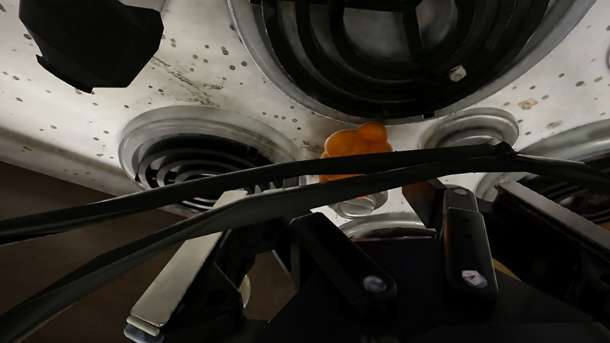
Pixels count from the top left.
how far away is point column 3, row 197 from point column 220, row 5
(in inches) around 9.1 in
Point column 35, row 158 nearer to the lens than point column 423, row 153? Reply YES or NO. NO
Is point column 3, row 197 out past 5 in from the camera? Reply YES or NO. YES
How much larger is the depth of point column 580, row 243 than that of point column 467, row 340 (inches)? around 2.0 in
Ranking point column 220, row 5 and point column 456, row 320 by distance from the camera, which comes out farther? point column 220, row 5
